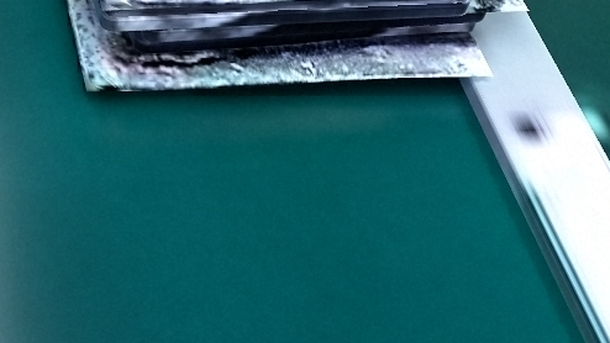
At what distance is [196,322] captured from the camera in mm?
489

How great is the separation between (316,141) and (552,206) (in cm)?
9.9

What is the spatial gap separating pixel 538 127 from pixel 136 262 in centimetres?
19.1

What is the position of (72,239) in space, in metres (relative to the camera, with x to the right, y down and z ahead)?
(-0.085, 0.025, 0.502)

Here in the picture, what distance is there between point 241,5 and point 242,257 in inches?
4.20

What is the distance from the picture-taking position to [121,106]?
556 millimetres

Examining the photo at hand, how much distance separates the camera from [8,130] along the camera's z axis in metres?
0.534

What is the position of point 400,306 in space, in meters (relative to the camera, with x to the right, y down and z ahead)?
(0.036, 0.050, 0.514)

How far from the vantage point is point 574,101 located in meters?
0.608

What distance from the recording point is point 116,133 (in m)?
0.545

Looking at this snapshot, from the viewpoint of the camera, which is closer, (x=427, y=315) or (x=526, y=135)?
(x=427, y=315)

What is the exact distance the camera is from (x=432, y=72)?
59.6cm

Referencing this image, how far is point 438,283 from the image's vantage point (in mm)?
526

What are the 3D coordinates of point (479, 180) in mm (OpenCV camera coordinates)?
(72, 4, 571)

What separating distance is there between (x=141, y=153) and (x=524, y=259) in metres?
0.157

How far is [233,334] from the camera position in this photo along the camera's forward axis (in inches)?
19.22

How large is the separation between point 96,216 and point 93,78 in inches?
2.73

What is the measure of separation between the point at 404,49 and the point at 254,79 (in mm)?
72

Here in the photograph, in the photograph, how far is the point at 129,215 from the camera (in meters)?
0.517
